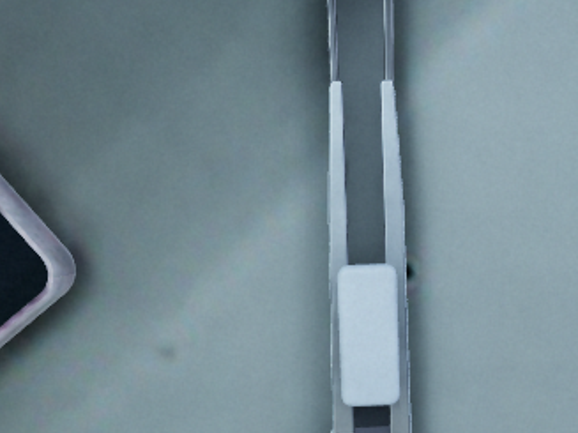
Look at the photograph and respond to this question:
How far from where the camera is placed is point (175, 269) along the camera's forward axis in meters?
0.152

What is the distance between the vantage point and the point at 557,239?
13.5 centimetres

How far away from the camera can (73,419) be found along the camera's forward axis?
0.518 ft

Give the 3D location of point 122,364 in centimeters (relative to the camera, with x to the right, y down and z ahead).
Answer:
(-4.1, 3.9, 15.5)

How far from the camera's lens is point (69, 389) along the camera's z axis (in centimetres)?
15.8

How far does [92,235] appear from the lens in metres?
0.155

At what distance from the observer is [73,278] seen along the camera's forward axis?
0.153m

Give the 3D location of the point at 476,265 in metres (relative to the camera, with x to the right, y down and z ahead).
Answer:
(0.049, 0.013, 0.139)

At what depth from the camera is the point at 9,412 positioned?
16.0 centimetres

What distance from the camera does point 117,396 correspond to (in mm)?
156

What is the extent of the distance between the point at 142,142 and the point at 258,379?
0.067m

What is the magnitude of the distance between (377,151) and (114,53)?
70 mm

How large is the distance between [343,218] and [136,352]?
0.218 feet

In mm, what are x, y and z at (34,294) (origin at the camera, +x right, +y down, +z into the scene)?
(-58, 19, 147)

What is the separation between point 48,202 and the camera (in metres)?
0.156
